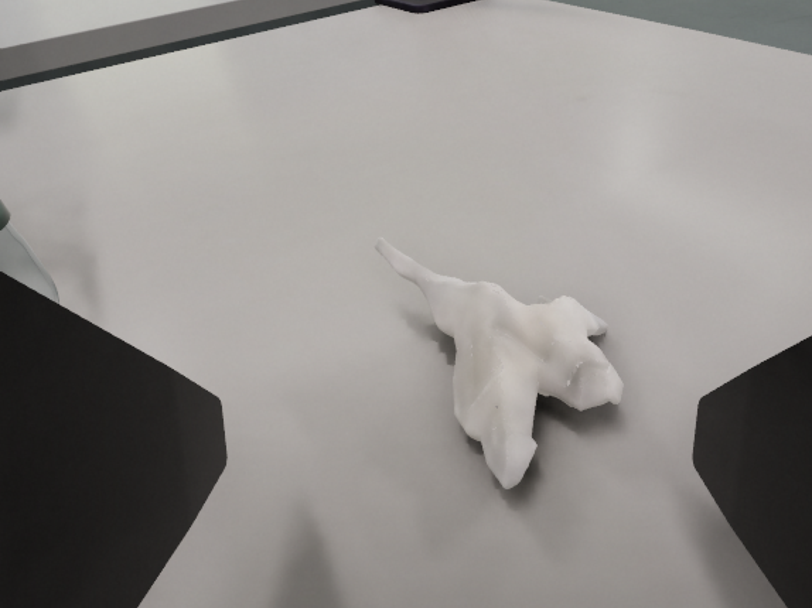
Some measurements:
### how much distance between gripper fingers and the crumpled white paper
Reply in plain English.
The crumpled white paper is located 1.5 inches from the end effector's fingertips.

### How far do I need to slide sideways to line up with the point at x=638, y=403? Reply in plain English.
Lining my fingers up with the point at x=638, y=403 takes a sideways move of 1.6 inches to the right.

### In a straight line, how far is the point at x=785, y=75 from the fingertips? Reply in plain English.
Straight-line range from the fingertips to the point at x=785, y=75: 11.0 inches.

